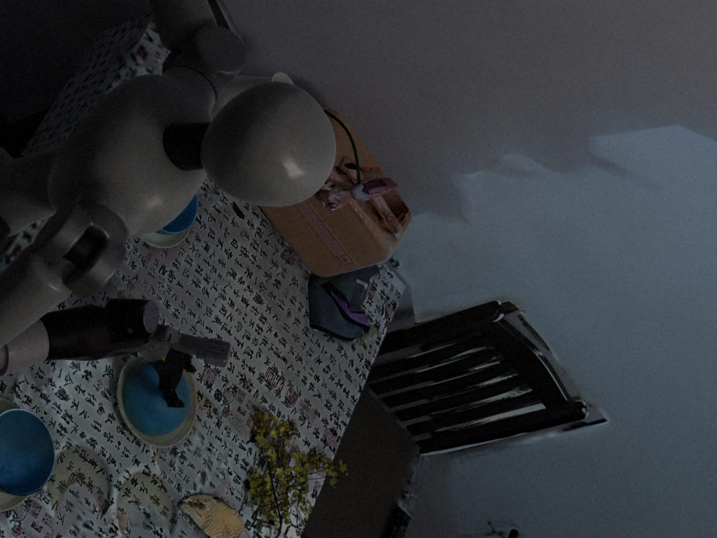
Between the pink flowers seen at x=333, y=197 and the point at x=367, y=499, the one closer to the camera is the pink flowers seen at x=333, y=197.
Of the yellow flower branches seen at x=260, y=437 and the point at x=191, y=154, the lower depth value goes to the point at x=191, y=154.
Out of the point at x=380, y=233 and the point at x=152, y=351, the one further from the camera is the point at x=380, y=233.
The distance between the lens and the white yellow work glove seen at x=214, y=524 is 11 feet.
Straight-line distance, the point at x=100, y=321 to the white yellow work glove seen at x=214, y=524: 2 feet.
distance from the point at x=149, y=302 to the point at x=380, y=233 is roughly 2 feet
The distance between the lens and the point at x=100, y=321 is 9 feet.
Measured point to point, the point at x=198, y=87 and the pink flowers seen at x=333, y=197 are 2 feet apart.
